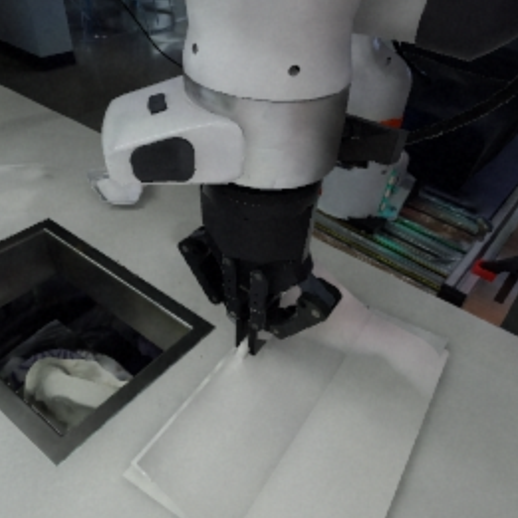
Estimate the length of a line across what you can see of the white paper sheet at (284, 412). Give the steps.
Real size ≈ 17.0 cm
Edge pixels: (223, 363), (392, 498)
Apparent size = √((392 - 223)² + (498 - 363)²) = 216 px
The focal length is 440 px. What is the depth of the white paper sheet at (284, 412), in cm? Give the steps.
Depth = focal length · real size / apparent size = 440 · 17.0 / 216 = 34.6 cm
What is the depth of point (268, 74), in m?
0.193
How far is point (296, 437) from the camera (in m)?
0.376
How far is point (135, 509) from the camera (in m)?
0.333
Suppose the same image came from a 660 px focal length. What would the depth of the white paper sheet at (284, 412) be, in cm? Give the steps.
Depth = focal length · real size / apparent size = 660 · 17.0 / 216 = 51.9 cm
